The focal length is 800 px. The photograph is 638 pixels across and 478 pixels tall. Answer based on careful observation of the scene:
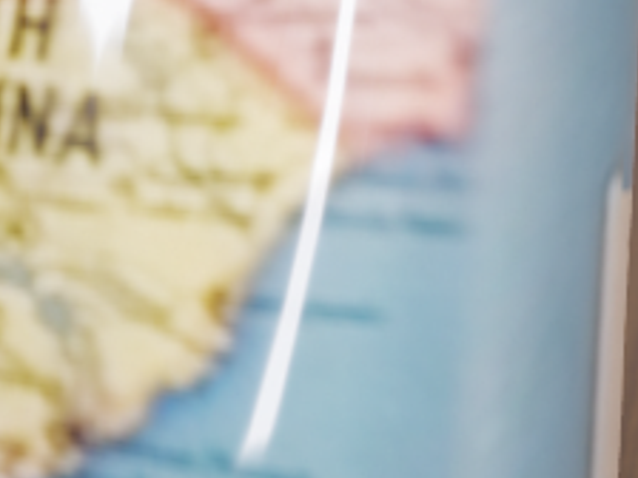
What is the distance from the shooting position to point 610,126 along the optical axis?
0.057m

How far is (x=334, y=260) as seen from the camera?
50 mm

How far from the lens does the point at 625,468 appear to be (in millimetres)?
306

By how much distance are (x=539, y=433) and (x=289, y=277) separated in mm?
18

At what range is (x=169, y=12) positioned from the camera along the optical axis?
0.051 m

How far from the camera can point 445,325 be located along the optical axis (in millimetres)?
51

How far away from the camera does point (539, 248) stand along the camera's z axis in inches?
2.10

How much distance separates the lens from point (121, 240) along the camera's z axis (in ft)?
0.168

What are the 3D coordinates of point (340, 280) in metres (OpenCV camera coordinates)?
(0.001, 0.002, 0.050)

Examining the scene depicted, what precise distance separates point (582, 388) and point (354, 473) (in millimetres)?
17

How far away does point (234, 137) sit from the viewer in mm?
50

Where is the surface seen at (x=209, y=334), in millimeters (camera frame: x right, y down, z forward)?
(-7, 6, 50)

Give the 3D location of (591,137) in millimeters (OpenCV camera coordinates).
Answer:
(17, -7, 56)

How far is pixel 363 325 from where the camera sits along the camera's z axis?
1.97 inches
